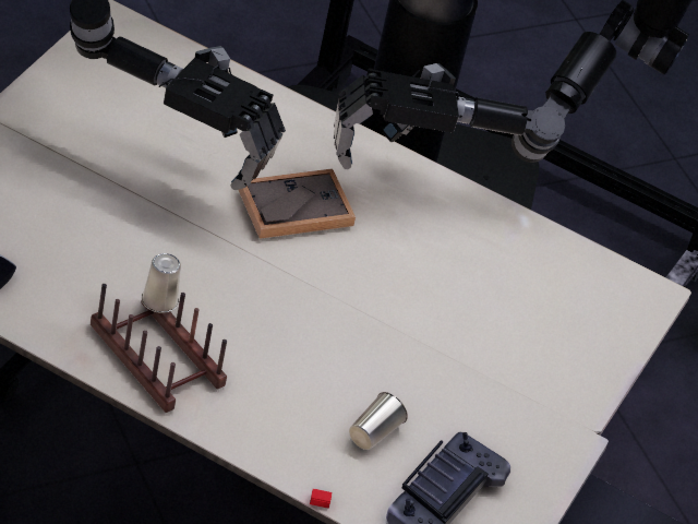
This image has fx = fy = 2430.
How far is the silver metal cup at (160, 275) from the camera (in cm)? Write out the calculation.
Real size ≈ 9.8 cm
Endpoints: (158, 313), (162, 253)
Size in the image = √((162 - 158)² + (313 - 253)²) = 60 px
Distance from the camera = focal length · real size / size in the image = 2430 · 9.8 / 60 = 396.9 cm
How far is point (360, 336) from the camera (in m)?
3.955
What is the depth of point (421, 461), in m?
3.790
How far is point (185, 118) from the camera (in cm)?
425.4
